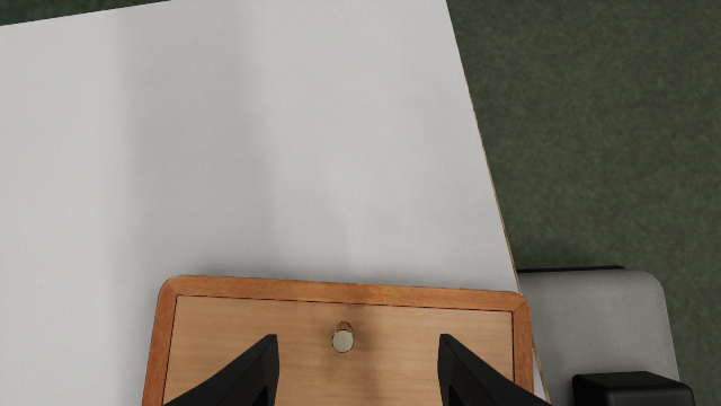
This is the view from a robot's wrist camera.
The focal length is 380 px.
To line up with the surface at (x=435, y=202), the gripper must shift right.
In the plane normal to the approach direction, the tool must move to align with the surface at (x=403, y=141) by 1.0 in to the right and 1.8 in up.
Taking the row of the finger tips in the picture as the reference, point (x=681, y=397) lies below it.
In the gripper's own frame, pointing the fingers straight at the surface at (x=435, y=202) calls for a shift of 1.6 in to the right and 0.6 in up.
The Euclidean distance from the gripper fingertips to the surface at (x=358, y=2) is 7.8 in.
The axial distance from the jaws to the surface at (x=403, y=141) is 4.5 in.
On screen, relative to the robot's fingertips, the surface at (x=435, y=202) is higher.
